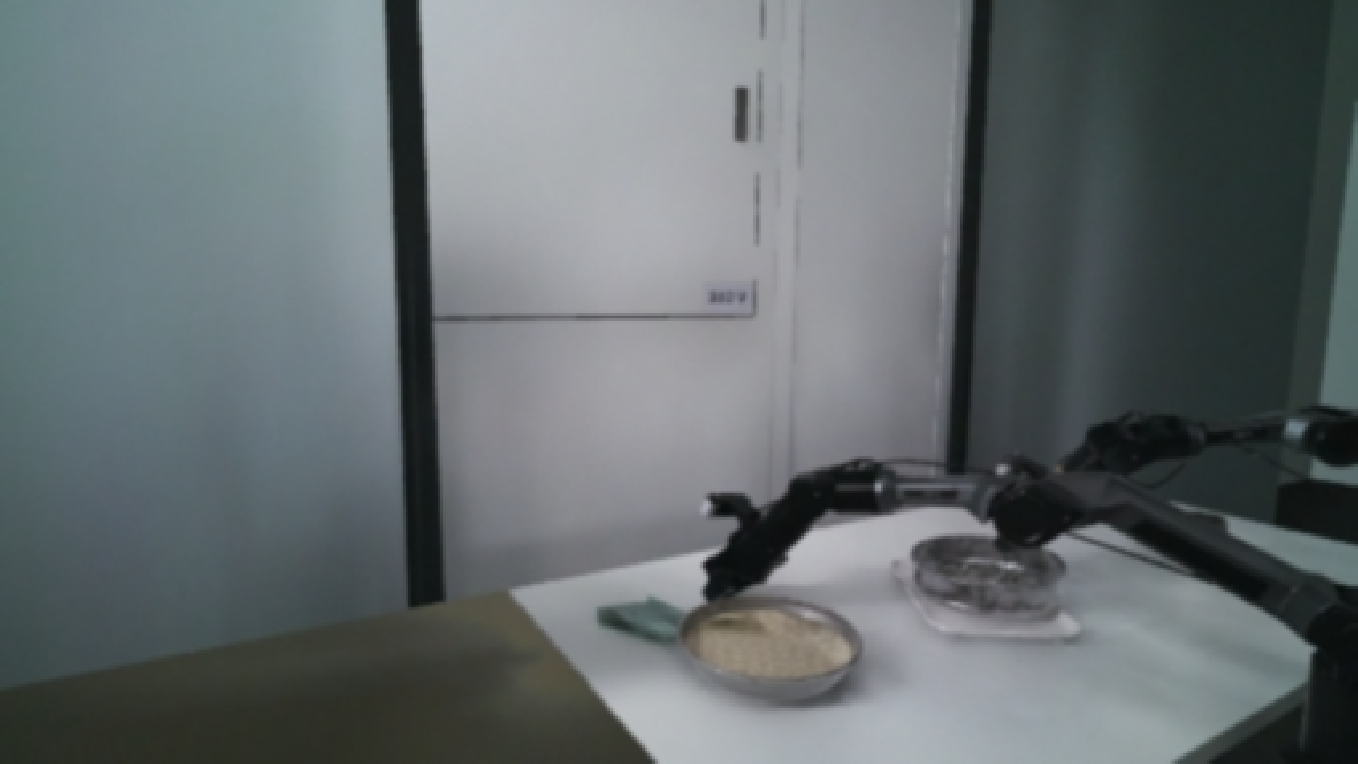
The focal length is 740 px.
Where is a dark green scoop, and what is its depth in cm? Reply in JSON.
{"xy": [667, 619], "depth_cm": 98.1}
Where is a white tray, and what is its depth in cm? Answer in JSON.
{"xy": [1022, 627], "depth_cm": 97.7}
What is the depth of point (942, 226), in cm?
211.1
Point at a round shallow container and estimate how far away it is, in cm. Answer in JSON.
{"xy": [778, 664], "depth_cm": 82.5}
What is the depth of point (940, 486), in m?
0.848
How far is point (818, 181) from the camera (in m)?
1.847
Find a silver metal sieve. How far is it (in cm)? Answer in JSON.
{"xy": [990, 595], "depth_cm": 98.8}
